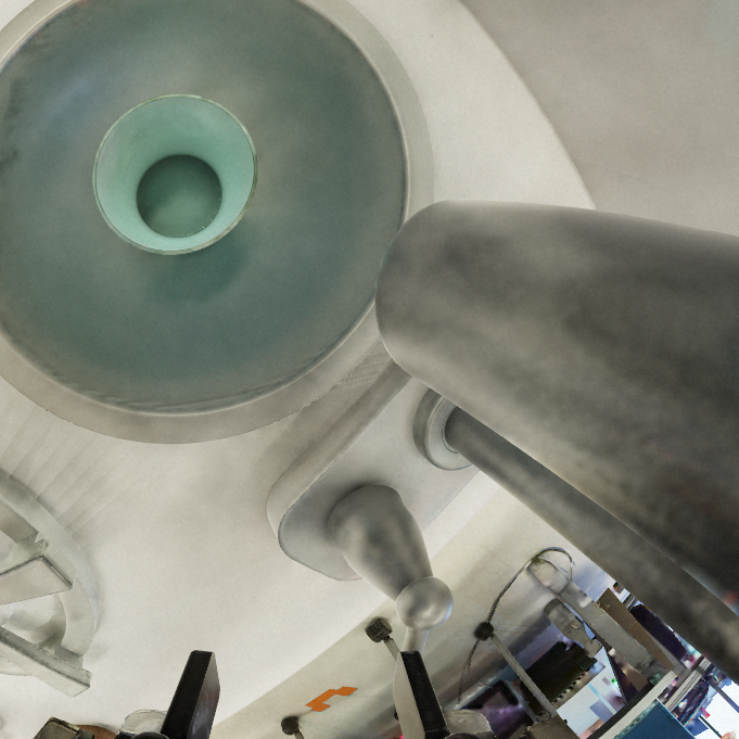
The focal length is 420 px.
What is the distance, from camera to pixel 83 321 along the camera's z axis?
0.411 ft

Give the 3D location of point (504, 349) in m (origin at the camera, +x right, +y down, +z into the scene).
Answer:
(0.008, -0.001, 0.024)

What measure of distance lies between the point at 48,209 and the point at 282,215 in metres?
0.10

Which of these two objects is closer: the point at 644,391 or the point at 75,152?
the point at 644,391

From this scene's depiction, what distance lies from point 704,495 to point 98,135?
18.9cm

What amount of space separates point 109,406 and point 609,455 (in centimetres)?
12.8

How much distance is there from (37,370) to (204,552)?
3.61 inches

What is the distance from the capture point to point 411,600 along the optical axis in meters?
0.10

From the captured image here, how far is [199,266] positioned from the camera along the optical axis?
0.536 ft

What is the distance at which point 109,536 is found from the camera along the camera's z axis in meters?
0.12

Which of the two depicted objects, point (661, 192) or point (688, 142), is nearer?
point (688, 142)

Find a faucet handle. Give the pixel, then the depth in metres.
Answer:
(398, 564), 0.114 metres

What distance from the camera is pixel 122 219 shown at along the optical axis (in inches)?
4.19

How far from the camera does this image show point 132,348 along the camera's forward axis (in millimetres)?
136

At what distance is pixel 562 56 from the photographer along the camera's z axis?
11.2cm

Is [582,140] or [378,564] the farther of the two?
[582,140]

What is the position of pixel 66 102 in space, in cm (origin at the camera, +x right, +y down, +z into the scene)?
(-10.5, -9.9, 10.0)

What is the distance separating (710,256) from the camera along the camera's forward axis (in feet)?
0.05

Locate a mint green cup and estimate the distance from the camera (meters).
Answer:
(196, 191), 0.153 meters
